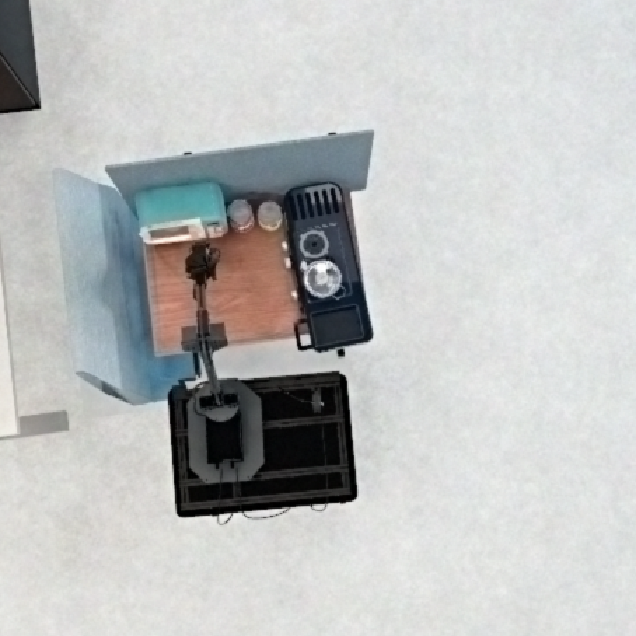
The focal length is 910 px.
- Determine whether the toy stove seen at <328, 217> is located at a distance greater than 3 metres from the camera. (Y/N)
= N
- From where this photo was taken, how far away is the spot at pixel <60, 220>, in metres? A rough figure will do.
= 2.4
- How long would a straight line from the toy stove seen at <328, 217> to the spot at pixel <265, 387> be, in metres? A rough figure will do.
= 0.5
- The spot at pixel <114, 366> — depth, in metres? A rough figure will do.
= 2.4
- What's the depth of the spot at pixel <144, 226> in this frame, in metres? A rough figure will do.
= 2.4
